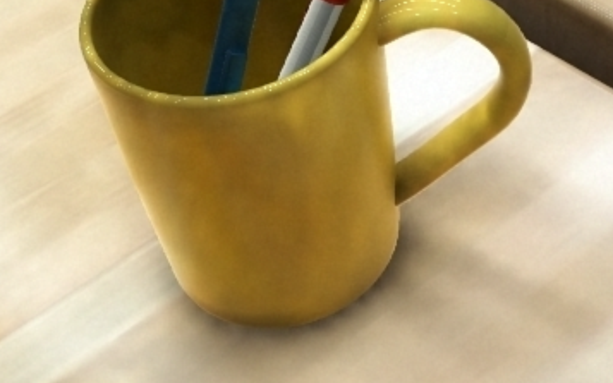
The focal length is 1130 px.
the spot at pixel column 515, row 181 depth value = 39 cm
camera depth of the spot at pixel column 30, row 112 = 45 cm
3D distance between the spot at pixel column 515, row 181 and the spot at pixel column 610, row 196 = 3 cm
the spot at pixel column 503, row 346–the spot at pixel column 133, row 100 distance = 14 cm
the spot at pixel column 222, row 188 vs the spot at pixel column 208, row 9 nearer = the spot at pixel column 222, row 188
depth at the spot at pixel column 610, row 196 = 38 cm
